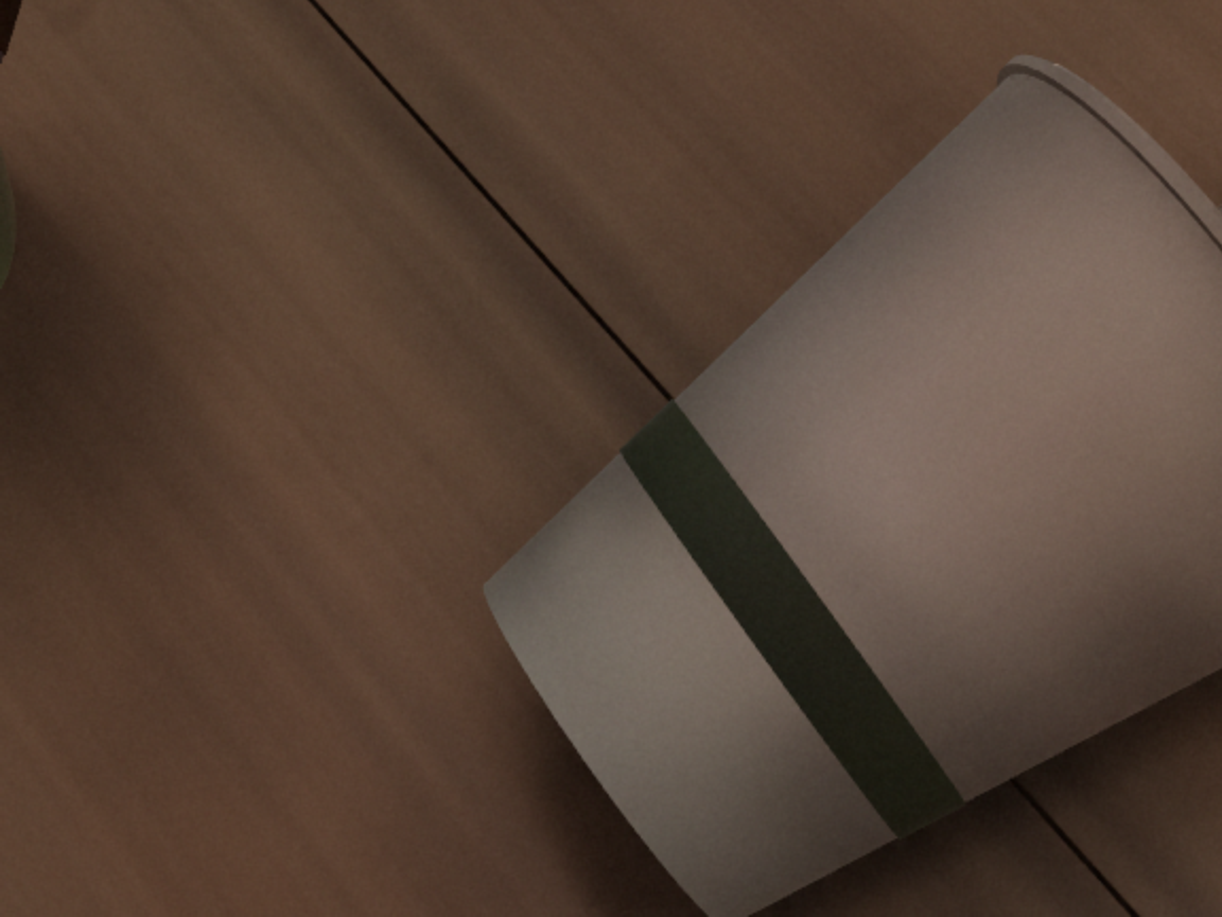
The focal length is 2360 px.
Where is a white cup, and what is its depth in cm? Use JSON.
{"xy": [819, 667], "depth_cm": 30.5}
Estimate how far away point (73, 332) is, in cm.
40.7
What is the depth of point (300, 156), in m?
0.417
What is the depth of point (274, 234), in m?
0.411
